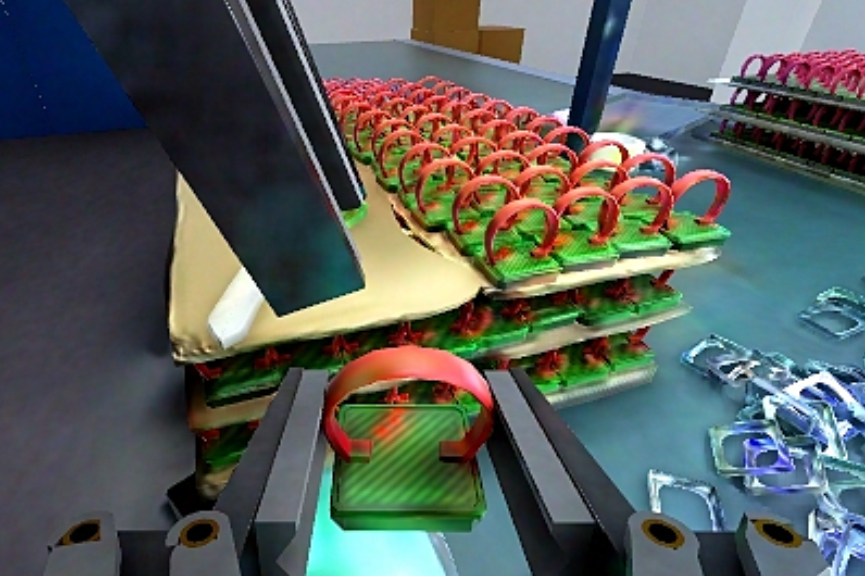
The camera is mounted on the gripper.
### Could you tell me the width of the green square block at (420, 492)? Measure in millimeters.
46 mm

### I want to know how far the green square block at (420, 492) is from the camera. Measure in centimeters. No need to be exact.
14 cm

